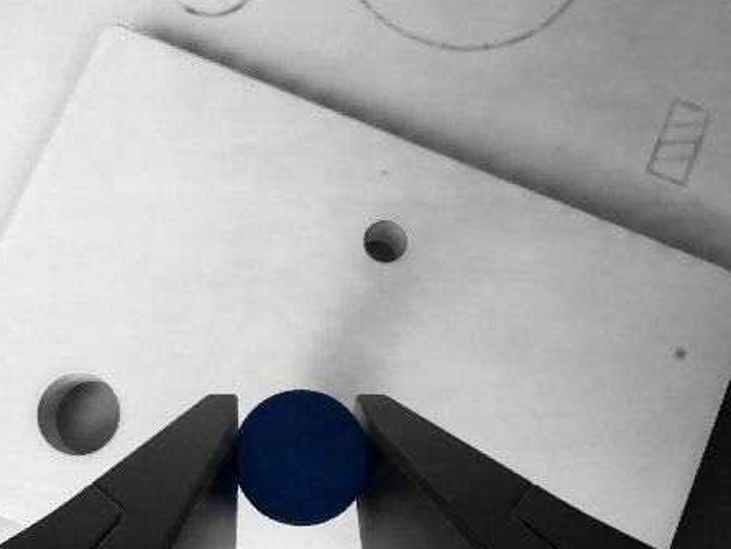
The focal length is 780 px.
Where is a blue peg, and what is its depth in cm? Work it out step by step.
Pixel: (309, 441)
Opposite edges: (233, 457), (369, 457)
Size in the image = 369 - 233 = 136 px
Real size: about 1.6 cm
Depth = focal length * real size / size in the image = 780 * 1.6 / 136 = 9.2 cm
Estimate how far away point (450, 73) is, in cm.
18.3
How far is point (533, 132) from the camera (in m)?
0.181
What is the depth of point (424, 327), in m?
0.161
